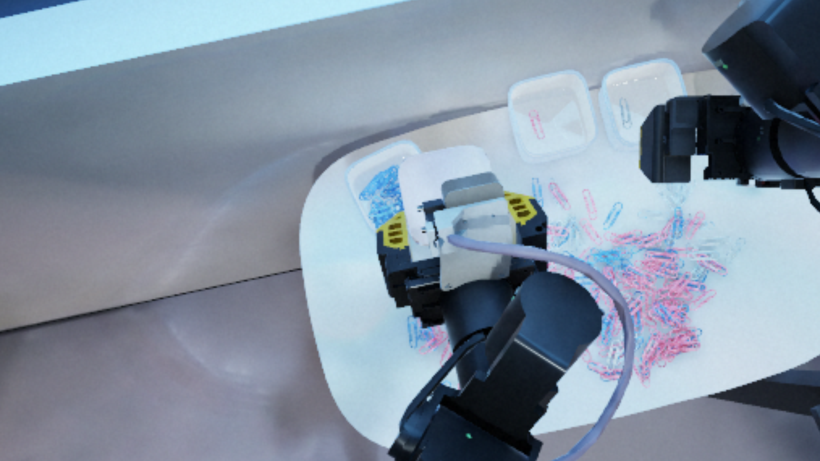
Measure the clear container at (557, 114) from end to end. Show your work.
Physical span: about 8.0 cm
Endpoints: (512, 126), (593, 106)
Span in pixels = sqrt((593 - 512)^2 + (126 - 106)^2) = 83 px
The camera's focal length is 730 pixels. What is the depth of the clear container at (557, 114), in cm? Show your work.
Distance from the camera = focal length * physical span / span in pixels = 730 * 8.0 / 83 = 70.4 cm
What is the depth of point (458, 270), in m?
0.530
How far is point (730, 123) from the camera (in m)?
0.539
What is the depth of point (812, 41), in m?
0.407
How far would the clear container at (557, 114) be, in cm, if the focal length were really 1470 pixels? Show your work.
Distance from the camera = focal length * physical span / span in pixels = 1470 * 8.0 / 83 = 141.7 cm
